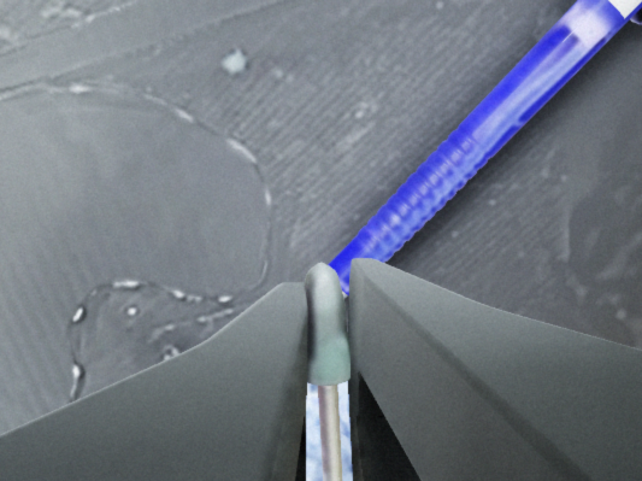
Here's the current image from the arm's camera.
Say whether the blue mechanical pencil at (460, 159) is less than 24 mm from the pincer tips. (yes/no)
no
